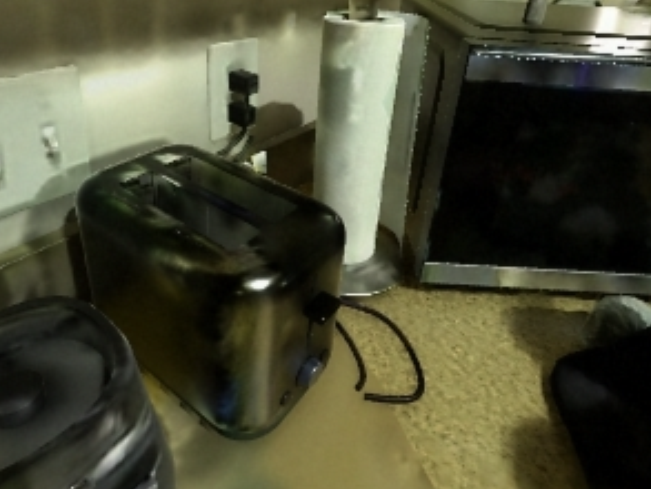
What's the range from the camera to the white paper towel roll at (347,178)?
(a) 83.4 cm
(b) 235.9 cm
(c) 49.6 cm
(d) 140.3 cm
c
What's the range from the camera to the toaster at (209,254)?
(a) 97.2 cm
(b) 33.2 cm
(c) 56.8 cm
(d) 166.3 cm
b
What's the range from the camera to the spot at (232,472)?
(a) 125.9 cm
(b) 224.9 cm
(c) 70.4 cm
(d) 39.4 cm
d
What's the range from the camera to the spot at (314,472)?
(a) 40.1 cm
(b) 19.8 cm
a
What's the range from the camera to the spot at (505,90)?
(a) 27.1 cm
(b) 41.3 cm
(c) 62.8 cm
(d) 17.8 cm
b
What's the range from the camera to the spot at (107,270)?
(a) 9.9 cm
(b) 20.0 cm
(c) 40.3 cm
c
